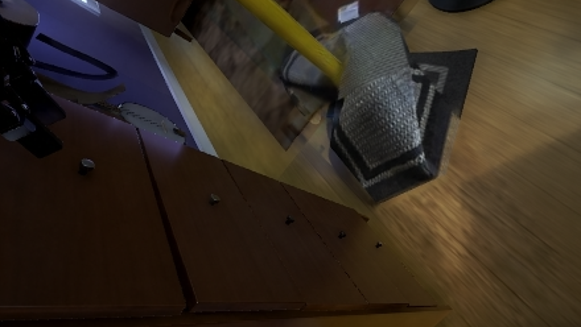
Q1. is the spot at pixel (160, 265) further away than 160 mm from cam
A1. Yep

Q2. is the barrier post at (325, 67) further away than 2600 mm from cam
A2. Nope

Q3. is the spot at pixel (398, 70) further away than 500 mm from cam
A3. Yep

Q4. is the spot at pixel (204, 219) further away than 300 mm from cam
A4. Yep

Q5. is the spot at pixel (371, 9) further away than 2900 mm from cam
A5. Nope

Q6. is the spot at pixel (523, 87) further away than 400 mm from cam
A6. Yep

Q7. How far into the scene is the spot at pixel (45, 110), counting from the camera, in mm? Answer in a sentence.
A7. The range from the camera to the spot at pixel (45, 110) is 309 mm.

